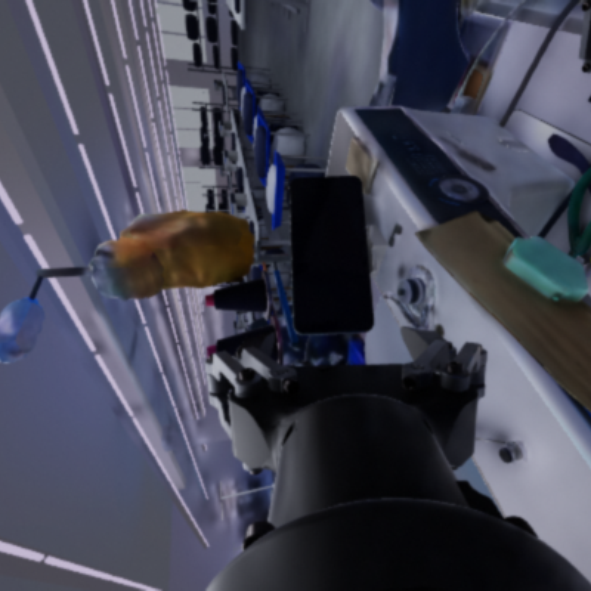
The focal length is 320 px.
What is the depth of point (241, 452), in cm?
11.9
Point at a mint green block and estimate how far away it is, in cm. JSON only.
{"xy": [532, 268], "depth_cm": 20.9}
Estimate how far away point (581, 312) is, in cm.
20.2
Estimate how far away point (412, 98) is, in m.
0.592
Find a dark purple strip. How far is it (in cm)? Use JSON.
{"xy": [559, 148], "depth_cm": 36.2}
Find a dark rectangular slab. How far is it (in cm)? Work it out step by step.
Pixel: (315, 213)
Endpoints: (291, 256), (367, 254)
Apparent size = √((367 − 291)² + (256 − 254)²) = 76 px
Actual size ≈ 7.3 cm
Depth = focal length × actual size ÷ apparent size = 320 × 7.3 ÷ 76 = 30.7 cm
